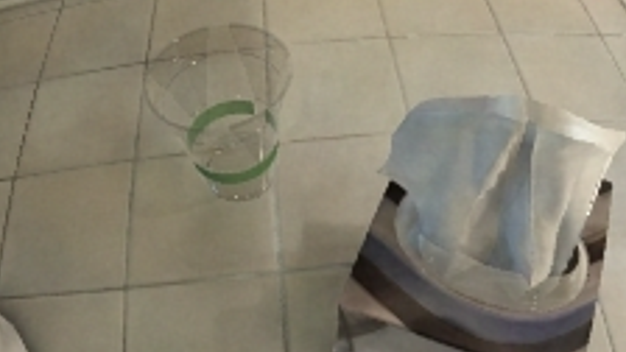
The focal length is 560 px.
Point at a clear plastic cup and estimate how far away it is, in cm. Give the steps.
Location: (210, 76)
Edges: (201, 178), (227, 22)
Span in the image = sqrt((227 - 201)^2 + (178 - 22)^2) = 158 px
True span: about 10.7 cm
Distance = focal length * true span / span in the image = 560 * 10.7 / 158 = 37.9 cm
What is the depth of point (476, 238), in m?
0.229
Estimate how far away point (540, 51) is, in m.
0.488
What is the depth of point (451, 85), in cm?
46.5
